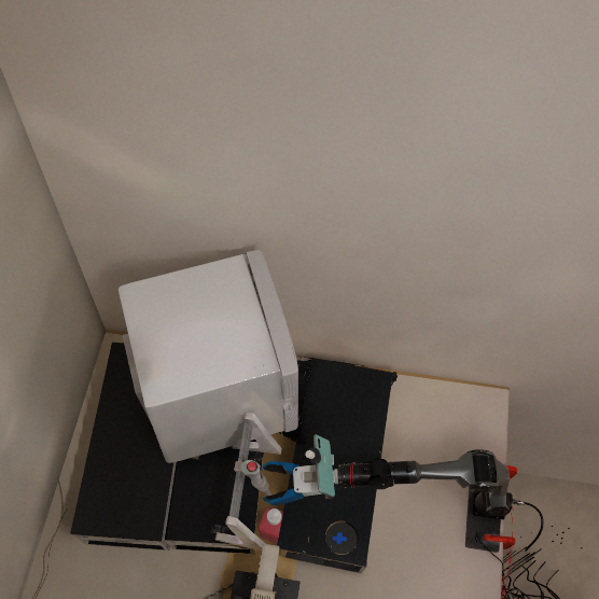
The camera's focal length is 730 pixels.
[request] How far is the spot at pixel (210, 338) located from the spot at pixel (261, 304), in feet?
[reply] 0.5 feet.
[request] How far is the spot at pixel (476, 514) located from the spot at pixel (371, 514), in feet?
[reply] 1.2 feet.
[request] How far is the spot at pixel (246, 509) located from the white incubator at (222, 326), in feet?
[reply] 1.9 feet.
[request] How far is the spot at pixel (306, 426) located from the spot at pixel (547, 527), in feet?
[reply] 4.4 feet.
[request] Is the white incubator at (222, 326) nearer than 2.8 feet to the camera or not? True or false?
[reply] False.
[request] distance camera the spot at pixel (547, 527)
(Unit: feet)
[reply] 9.5 feet.
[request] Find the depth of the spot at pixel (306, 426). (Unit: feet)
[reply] 7.0 feet.
